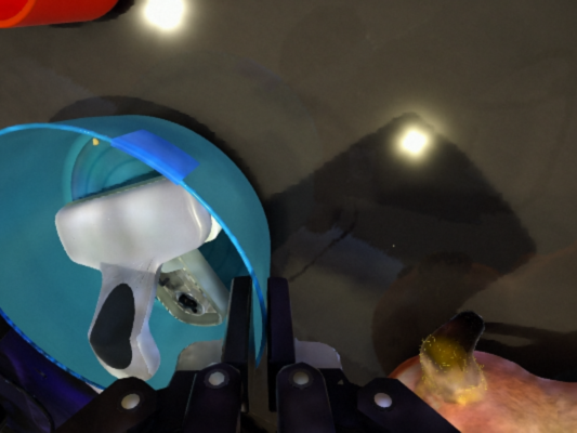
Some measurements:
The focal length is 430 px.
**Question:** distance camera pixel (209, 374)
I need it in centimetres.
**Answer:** Its depth is about 10.1 centimetres.

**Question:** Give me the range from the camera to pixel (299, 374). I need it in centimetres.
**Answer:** It's 10.2 centimetres away.

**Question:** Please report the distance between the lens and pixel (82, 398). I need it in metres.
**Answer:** Estimated at 0.431 metres.

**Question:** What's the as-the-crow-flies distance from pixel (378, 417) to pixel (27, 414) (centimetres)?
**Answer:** It's about 53.3 centimetres.

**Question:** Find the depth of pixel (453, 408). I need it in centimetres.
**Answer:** Roughly 15.4 centimetres.

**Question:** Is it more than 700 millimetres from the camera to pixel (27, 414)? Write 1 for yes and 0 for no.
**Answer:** 0

